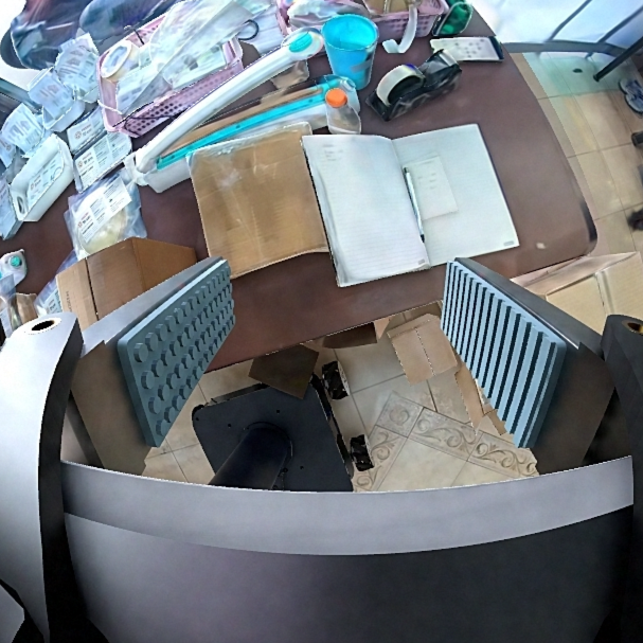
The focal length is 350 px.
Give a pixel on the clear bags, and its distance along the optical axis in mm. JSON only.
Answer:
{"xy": [188, 13], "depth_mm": 402}

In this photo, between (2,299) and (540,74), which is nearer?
(2,299)

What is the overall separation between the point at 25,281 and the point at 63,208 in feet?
0.740

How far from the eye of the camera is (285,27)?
48.0 cm

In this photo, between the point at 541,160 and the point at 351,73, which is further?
the point at 541,160

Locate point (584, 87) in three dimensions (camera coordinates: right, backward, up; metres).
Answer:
(1.265, -1.109, 1.160)

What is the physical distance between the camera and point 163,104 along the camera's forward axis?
544mm

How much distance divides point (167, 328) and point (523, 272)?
0.649m

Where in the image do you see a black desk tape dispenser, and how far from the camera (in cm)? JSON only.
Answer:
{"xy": [443, 72], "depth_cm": 49.2}

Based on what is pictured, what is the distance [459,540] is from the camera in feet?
0.060

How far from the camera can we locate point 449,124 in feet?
1.821

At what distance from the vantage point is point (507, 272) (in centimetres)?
57.1

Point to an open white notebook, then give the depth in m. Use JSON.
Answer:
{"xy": [370, 226], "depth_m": 0.522}

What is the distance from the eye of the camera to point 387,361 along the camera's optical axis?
1350 millimetres

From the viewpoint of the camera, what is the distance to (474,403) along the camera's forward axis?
3.732 ft

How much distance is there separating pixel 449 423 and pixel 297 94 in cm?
128.9

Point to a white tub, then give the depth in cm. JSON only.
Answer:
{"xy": [28, 189], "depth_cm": 65.7}

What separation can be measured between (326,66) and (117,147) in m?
0.474

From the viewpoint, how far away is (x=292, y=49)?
0.375m

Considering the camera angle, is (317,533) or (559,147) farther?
(559,147)

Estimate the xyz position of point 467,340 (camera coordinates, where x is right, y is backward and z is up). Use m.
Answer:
(0.037, -0.085, -0.005)
